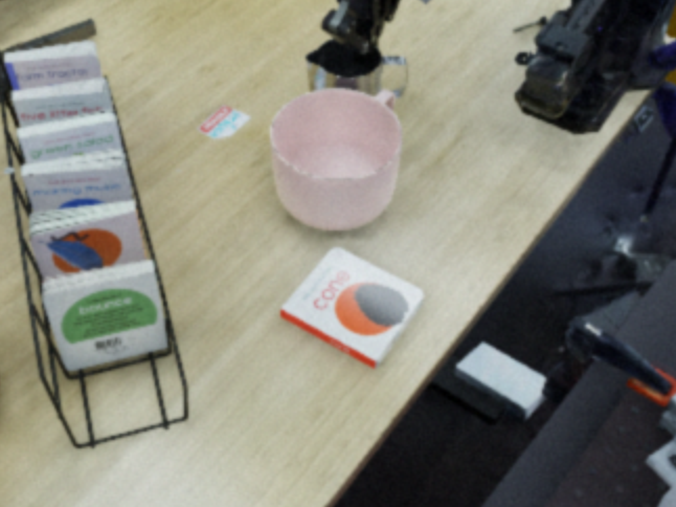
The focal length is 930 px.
From this vantage point, how far off is the black wire book rack located at <49, 340>?
roughly 0.743 m
How far away from the viewer does the white book located at <105, 321> sit?
roughly 0.765 m
how about the pink mug located at <321, 143>, is it farther than 0.52 m from the camera
Reply YES or NO.
YES
How far from the camera would you say the spot at pixel <649, 315> is?
roughly 0.911 m
In this image, which is closer: the spot at pixel <59, 248> or the spot at pixel <216, 164>?
the spot at pixel <59, 248>
which is nearer, the spot at pixel <641, 451> or the spot at pixel <260, 24>
the spot at pixel <641, 451>
How far away from the viewer does the spot at pixel <614, 166> sit?
roughly 2.043 m
